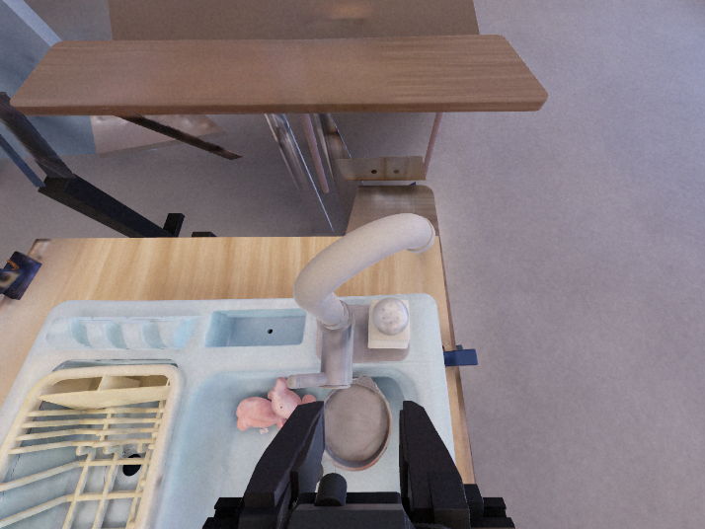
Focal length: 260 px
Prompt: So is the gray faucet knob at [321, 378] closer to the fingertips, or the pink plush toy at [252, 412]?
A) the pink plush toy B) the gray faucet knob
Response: B

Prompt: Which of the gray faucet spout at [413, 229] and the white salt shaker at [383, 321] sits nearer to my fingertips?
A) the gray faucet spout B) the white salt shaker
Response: B

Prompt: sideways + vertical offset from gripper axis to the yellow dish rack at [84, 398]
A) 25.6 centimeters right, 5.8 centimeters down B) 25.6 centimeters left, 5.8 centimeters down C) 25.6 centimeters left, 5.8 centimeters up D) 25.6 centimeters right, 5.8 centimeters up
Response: B

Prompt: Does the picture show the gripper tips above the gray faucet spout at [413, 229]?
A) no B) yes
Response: A

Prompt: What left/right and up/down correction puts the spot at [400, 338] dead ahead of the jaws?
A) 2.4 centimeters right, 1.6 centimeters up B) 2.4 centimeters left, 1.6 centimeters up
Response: A

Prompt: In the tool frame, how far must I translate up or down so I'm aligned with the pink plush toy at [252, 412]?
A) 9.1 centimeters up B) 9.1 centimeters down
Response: B

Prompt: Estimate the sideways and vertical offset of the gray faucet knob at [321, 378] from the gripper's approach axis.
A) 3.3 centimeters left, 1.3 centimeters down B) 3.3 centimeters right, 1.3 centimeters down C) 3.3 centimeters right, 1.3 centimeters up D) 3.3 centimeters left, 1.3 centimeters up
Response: A

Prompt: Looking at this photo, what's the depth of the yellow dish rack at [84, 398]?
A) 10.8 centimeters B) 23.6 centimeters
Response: B

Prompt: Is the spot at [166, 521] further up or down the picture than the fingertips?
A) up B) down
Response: B

